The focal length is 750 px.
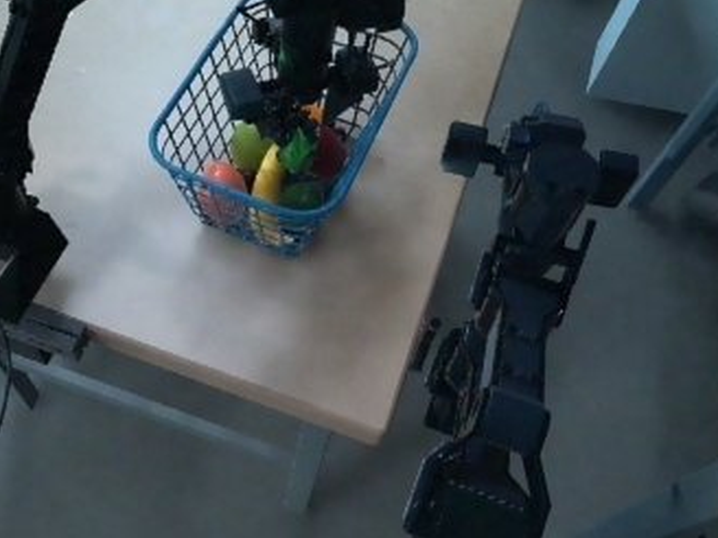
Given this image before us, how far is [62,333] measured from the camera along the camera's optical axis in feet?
2.938

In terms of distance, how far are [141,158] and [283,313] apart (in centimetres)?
32.1

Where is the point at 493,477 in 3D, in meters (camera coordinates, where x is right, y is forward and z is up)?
(0.098, 0.569, -0.156)

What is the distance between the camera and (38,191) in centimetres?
100.3

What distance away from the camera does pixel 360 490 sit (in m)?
1.805

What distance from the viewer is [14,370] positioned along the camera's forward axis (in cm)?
161.4

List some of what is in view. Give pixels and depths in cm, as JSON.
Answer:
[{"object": "blue plastic basket", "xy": [399, 79], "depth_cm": 94.7}]

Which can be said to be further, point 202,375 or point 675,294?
point 675,294

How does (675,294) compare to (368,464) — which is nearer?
(368,464)

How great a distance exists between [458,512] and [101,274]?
613mm

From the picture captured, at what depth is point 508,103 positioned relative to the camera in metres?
2.526

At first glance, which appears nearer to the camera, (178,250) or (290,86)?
(290,86)

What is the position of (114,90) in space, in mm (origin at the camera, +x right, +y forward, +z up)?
(-371, 1113, 271)

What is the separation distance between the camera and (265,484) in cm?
177.7

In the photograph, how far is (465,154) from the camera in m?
0.796

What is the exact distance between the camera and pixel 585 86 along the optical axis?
2605 mm

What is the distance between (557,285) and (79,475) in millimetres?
1403

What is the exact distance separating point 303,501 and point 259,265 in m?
0.849
